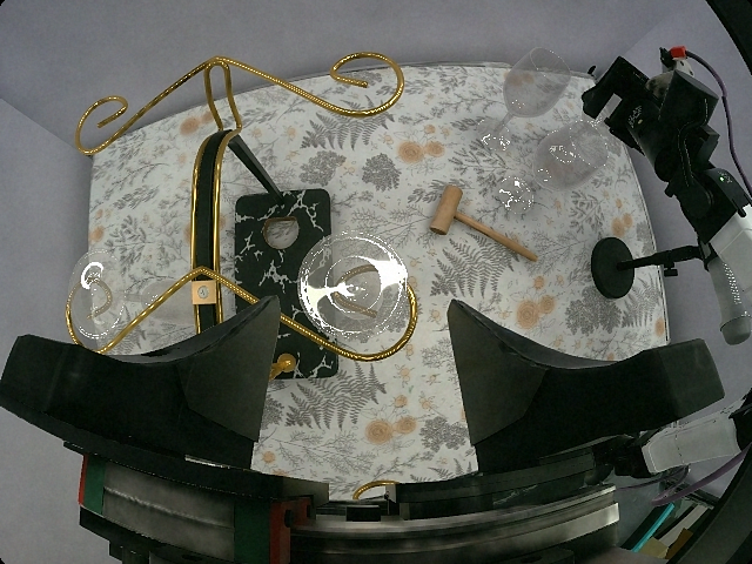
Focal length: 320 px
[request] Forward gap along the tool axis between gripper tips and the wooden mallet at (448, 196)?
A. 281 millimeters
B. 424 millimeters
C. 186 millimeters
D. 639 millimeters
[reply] A. 281 millimeters
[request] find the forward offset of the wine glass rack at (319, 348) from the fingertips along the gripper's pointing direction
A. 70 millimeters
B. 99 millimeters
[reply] B. 99 millimeters
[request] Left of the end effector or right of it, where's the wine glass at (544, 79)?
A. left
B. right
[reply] B. right
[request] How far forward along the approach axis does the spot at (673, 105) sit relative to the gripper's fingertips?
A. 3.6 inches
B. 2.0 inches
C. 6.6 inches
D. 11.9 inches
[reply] C. 6.6 inches
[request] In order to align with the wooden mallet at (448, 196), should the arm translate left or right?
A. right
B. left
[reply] A. right
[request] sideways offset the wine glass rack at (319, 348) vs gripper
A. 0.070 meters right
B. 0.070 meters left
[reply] B. 0.070 meters left
